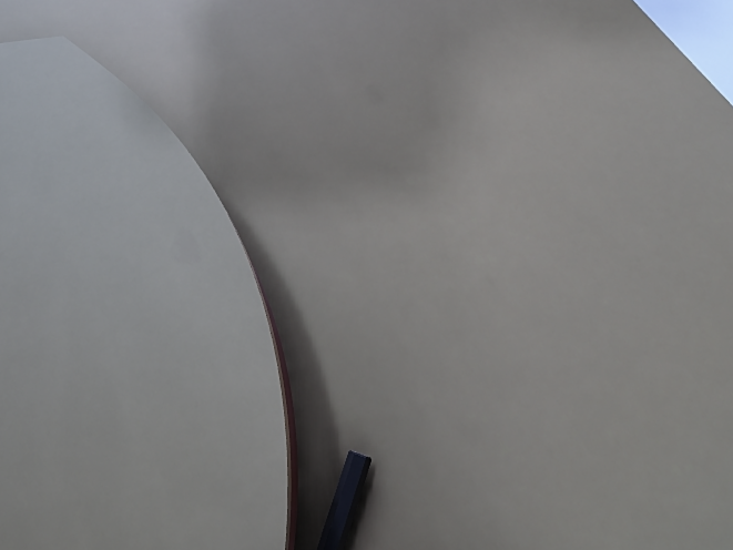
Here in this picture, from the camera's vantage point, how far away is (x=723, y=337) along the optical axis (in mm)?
158

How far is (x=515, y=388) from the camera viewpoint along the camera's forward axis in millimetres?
152

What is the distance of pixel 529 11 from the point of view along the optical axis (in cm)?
19.6

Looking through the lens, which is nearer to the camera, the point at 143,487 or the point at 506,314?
the point at 143,487

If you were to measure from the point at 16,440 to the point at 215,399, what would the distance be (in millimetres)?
52

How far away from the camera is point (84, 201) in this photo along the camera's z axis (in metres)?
0.14

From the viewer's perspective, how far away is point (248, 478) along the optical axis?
0.383 ft

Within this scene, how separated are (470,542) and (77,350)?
120 mm

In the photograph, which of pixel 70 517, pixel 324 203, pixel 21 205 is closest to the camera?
pixel 70 517

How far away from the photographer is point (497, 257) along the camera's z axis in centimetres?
16.6

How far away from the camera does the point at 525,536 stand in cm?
14.0

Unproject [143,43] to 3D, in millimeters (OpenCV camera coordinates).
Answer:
(-86, -88, 192)

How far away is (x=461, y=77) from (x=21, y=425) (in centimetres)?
17.6

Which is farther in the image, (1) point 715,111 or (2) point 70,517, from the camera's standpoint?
(1) point 715,111

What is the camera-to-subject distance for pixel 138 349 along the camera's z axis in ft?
0.41

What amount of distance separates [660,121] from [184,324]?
6.67 inches

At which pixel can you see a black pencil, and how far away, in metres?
[347,498], 0.136 metres

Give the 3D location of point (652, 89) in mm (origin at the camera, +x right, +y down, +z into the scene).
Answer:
(98, -64, 186)
